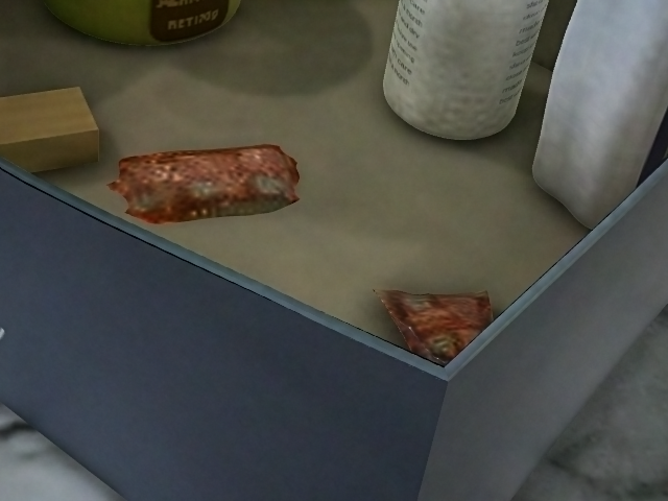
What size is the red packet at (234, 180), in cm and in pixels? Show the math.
Actual span ≈ 6.4 cm
Endpoints: (118, 192), (299, 174)
Span in pixels = √((299 - 118)² + (192 - 174)²) = 182 px
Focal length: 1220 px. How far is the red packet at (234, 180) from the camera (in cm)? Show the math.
Distance from the camera = focal length · actual span / span in pixels = 1220 · 6.4 / 182 = 42.9 cm
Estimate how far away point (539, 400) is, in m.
0.300
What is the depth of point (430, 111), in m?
0.452
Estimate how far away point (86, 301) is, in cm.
27.0
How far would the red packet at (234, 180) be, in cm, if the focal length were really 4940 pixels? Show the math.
Distance from the camera = focal length · actual span / span in pixels = 4940 · 6.4 / 182 = 173.7 cm
